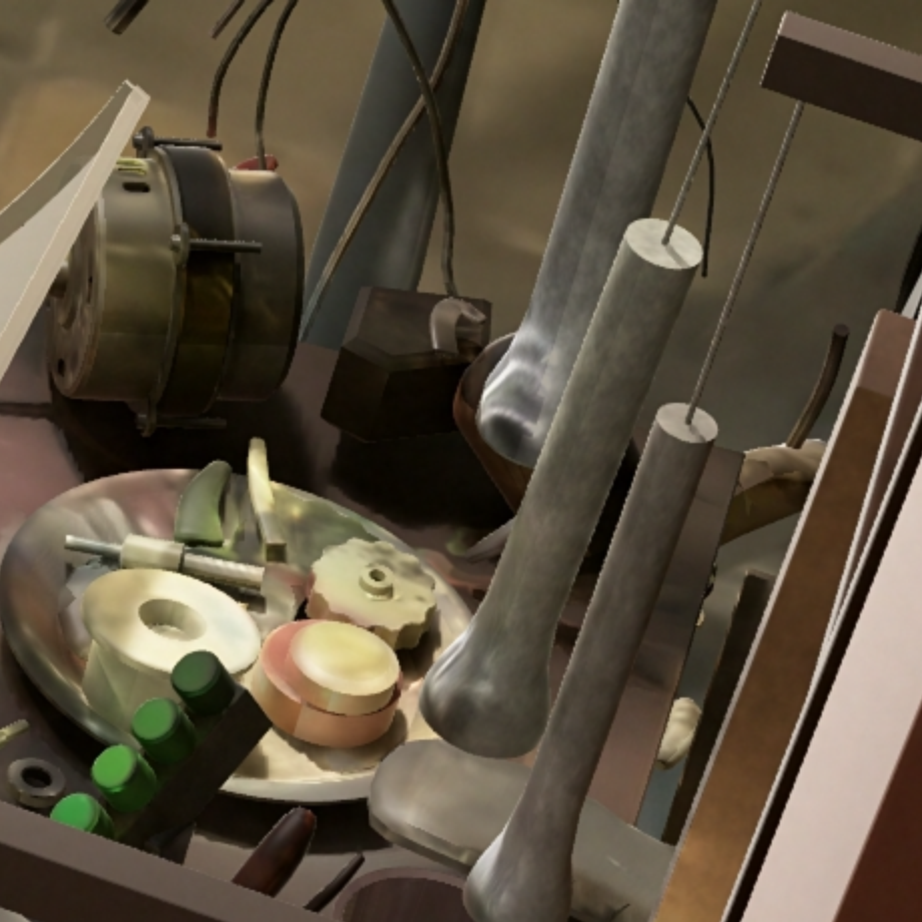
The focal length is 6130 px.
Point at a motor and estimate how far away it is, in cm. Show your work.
Pixel: (145, 279)
Edge pixels: (128, 406), (253, 170)
Apparent size = sqrt((253 - 128)**2 + (406 - 170)**2) = 267 px
True size ~ 9.5 cm
Depth = focal length * true size / apparent size = 6130 * 9.5 / 267 = 218.1 cm
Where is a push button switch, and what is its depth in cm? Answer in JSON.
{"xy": [183, 782], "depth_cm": 195.4}
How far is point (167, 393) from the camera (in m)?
2.166
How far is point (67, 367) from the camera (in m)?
2.183
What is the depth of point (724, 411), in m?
3.209
